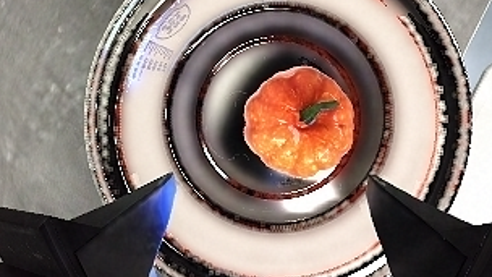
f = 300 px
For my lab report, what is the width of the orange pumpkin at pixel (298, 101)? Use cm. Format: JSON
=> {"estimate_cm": 7.2}
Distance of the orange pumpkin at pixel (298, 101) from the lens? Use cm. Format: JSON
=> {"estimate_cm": 18.6}
